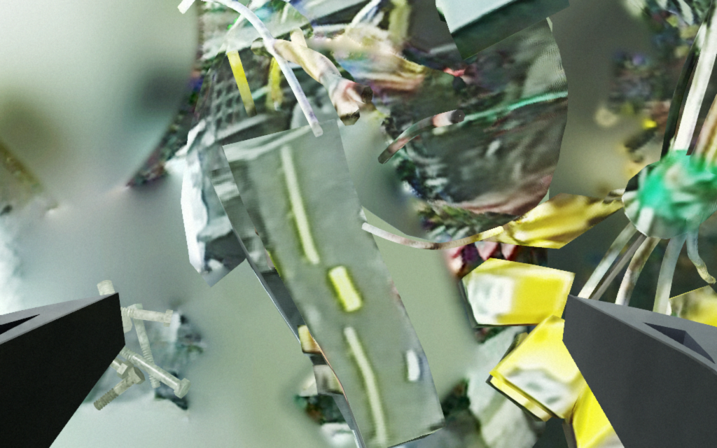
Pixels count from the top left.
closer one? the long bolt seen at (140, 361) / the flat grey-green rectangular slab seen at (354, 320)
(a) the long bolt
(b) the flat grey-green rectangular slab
b
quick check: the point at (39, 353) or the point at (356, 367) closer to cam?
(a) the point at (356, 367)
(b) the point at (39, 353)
b
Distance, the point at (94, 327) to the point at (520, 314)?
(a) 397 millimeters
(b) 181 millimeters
b
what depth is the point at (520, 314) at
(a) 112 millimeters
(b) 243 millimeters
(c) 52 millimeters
b
